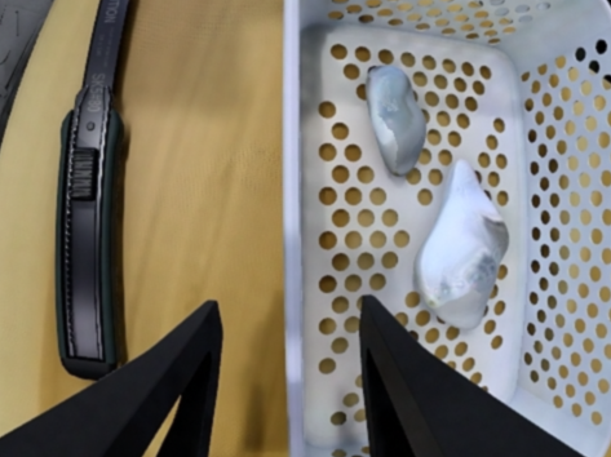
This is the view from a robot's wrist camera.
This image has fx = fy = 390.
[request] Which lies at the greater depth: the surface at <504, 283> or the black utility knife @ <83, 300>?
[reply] The surface at <504, 283>, I'd say.
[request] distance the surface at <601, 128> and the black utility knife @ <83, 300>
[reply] About 289mm apart.
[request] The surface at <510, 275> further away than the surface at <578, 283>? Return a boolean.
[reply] true
